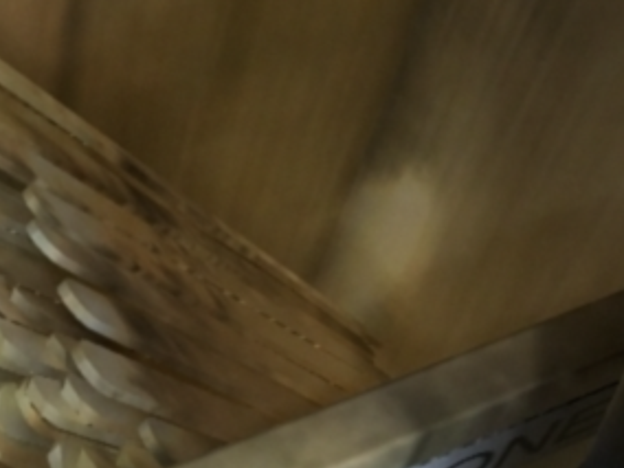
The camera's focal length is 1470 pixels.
(1) Work out which of the spot at (x=572, y=407) and the spot at (x=212, y=27) is closer to the camera. Reply in plain English.
Solution: Pretty sure it's the spot at (x=572, y=407).
(2) Depth to the spot at (x=150, y=341), please. Reply in plain English.
Solution: Depth: 143 mm.
(3) Quick check: how far is the spot at (x=150, y=341) from the spot at (x=16, y=418)? Reply in plain English.
Solution: It's about 19 mm.
(4) 280 mm — is the spot at (x=16, y=418) closer than that to the camera?
Solution: yep
(5) Under 80 mm from the camera, the spot at (x=201, y=313)?
Solution: nope
(6) Can you tell how far the spot at (x=223, y=231) is from the camera? Reply in plain English.
Solution: That's 202 mm.
(7) What distance separates the spot at (x=409, y=277) from the camera? Reply in plain English.
Solution: The spot at (x=409, y=277) sits about 242 mm away.
(8) how far away is the spot at (x=223, y=231) from the spot at (x=201, y=313)
Reply in plain English.
Solution: I'd say 33 mm.
